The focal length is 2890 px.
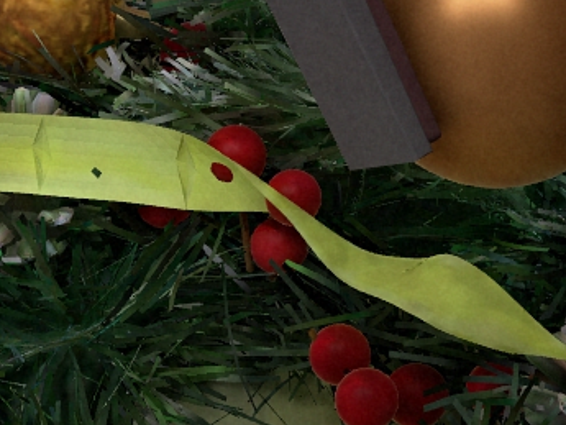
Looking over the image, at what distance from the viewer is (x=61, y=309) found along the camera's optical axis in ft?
2.373

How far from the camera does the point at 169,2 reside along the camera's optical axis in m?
0.767

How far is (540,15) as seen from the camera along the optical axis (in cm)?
43.9

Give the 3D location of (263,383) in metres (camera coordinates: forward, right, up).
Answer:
(0.746, -0.005, -0.044)

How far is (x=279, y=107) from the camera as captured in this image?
0.702 m

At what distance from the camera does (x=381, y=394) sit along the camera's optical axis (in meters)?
0.659

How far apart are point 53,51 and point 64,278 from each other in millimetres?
58

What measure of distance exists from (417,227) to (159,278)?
66mm

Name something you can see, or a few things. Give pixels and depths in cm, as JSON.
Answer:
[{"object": "yellow ribbon", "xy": [151, 178], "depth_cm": 71.2}]

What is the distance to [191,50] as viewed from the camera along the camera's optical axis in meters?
0.736

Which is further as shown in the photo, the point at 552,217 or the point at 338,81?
the point at 552,217

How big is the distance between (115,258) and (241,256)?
0.106 feet

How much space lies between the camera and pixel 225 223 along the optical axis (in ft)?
2.354

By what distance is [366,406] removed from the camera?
65.9cm

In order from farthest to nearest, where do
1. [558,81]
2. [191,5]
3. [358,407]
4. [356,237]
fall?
[191,5]
[356,237]
[358,407]
[558,81]

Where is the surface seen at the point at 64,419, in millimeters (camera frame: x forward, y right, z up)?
(728, -55, -52)

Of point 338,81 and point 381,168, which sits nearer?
point 338,81

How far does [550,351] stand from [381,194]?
0.090m
